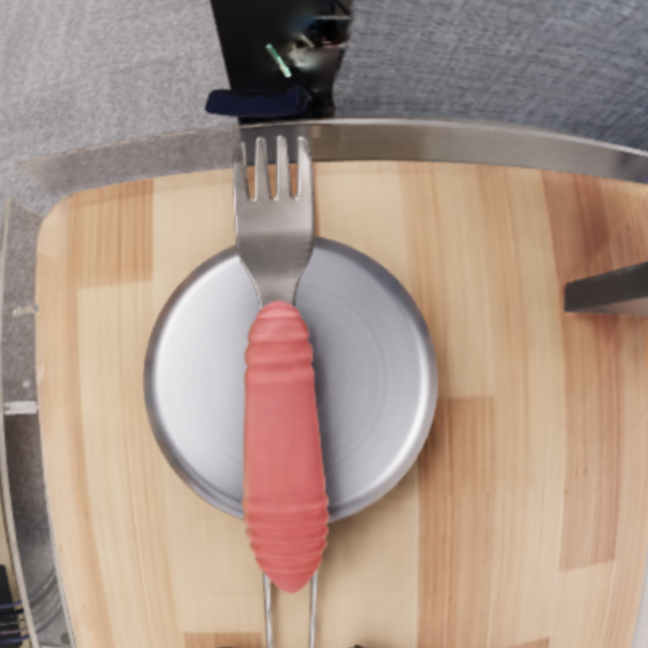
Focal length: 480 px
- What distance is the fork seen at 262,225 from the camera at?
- 142 mm
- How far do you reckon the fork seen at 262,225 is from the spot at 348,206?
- 44 mm
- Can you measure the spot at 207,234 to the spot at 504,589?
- 177 mm
